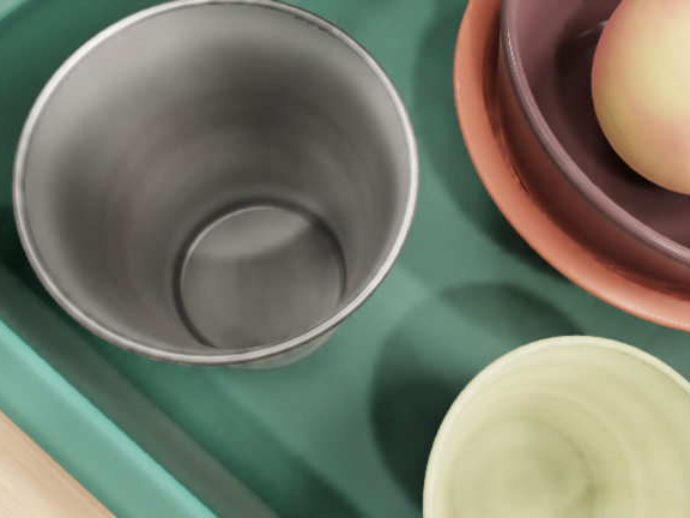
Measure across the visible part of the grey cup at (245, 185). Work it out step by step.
Real span ≈ 7.9 cm
Edges: (11, 185), (418, 185)
Span in pixels = 418 - 11 = 407 px
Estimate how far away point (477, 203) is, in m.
0.242
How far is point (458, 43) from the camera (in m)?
0.203
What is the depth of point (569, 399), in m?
0.204
